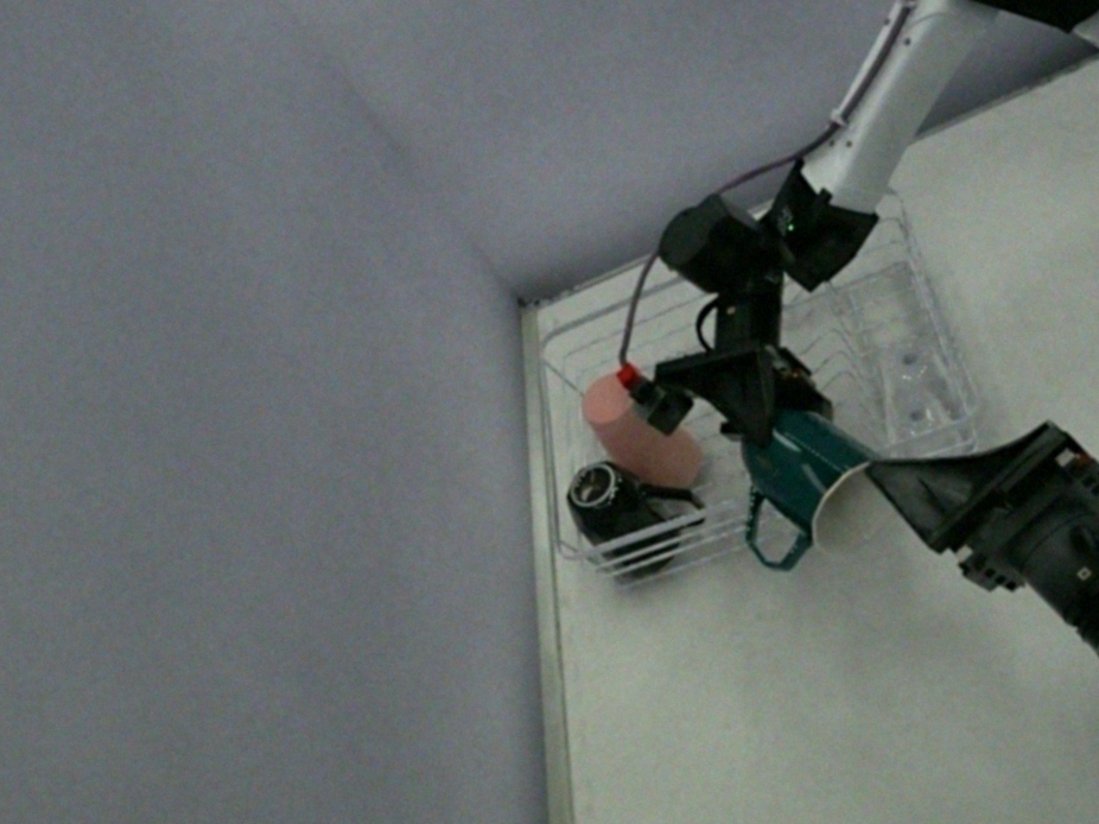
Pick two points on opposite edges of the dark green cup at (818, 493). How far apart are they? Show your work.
Physical size ≈ 11.0 cm
Edge pixels: (814, 413), (822, 551)
Apparent size = √((822 − 814)² + (551 − 413)²) = 138 px
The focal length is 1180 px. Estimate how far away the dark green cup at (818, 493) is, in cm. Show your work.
Distance from the camera = focal length × physical size ÷ apparent size = 1180 × 11.0 ÷ 138 = 94.1 cm
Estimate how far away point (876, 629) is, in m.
1.049
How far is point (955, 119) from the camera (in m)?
1.331
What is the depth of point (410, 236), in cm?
132.3
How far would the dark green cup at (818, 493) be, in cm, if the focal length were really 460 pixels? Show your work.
Distance from the camera = focal length × physical size ÷ apparent size = 460 × 11.0 ÷ 138 = 36.7 cm
